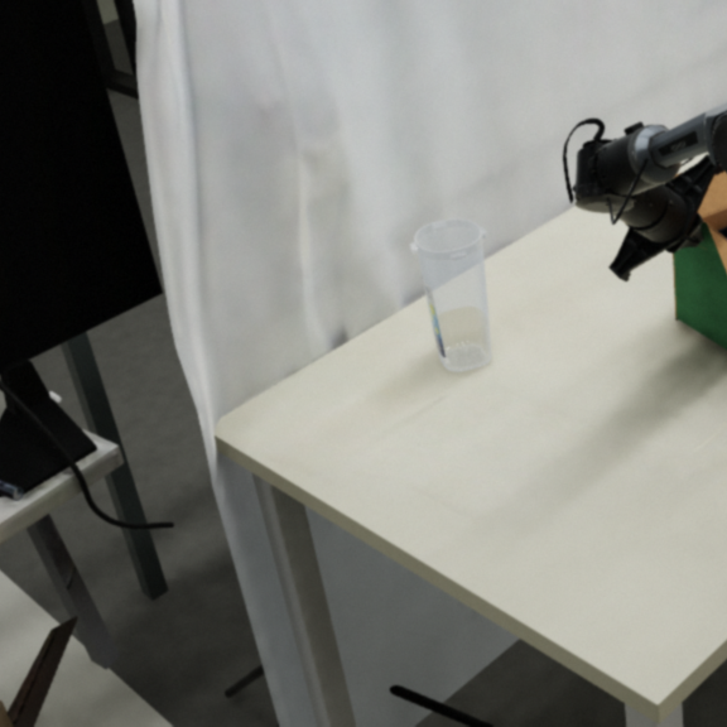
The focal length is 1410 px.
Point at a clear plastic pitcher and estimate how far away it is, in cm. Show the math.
Location: (449, 254)
Edge pixels: (447, 219), (454, 371)
Span in pixels = sqrt((454 - 447)^2 + (371 - 219)^2) = 152 px
True span ≈ 18.2 cm
Depth = focal length * true span / span in pixels = 1410 * 18.2 / 152 = 168.8 cm
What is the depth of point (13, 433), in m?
1.636
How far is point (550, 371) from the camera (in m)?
1.696
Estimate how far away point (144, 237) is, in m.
1.701
